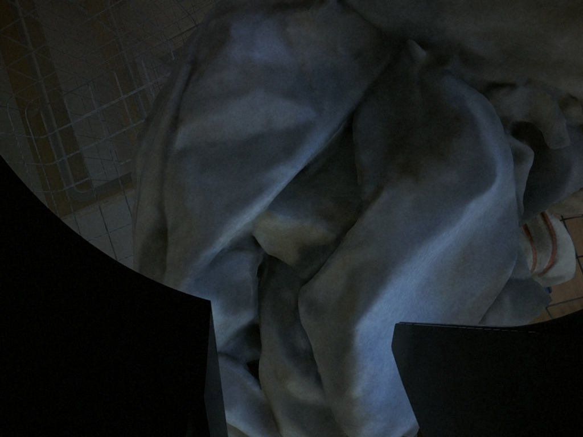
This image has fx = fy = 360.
Looking at the surface at (253,13) and the surface at (526,380), the camera sits closer to the surface at (526,380).
The Euclidean distance from the surface at (253,13) to the surface at (526,380) measures 21 cm.
Relative to the camera, the surface at (431,133) sits at a depth of 18 cm.
From the viewpoint of this photo, the surface at (278,196) is 19 cm away.
The estimated depth of the surface at (203,138) from the camera is 18 cm.
